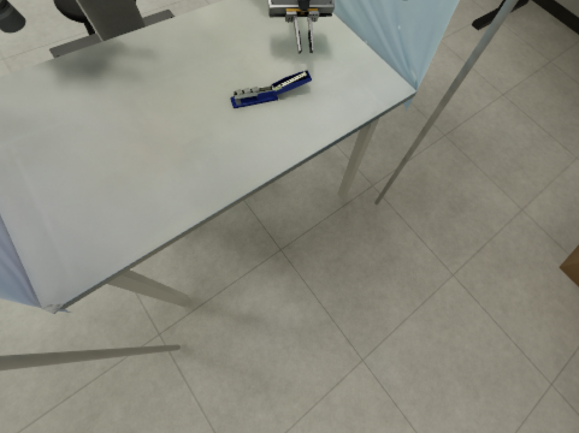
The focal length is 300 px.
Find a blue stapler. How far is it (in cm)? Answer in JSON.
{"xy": [255, 98], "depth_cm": 79.7}
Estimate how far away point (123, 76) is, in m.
0.786
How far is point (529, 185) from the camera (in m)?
1.717
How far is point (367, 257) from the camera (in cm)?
143.9
